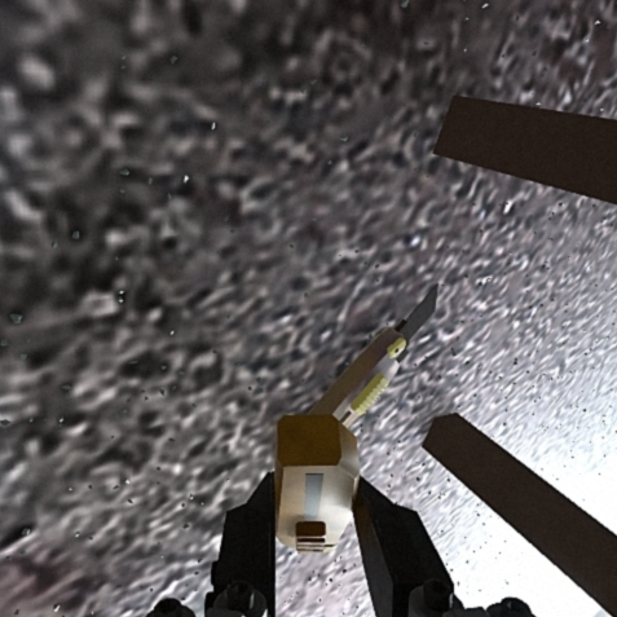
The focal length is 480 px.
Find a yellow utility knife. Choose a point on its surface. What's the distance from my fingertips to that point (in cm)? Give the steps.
Where the fingertips would meet: pixel (311, 481), depth ~ 15.7 cm
Yellow utility knife: pixel (309, 488), depth ~ 12.7 cm
Ahead = object depth - fingertip depth = 12.7 - 15.7 = -3.0 cm
Right of the fingertips ~ -0.3 cm
Down from the fingertips ~ -1.0 cm
Total distance = sqrt(ahead**2 + right**2 + down**2) = sqrt((-3.0)**2 + (-0.3)**2 + (-1.0)**2) = 3.2 cm
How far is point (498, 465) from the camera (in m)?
0.326
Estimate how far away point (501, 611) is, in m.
0.085
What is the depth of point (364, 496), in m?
0.132
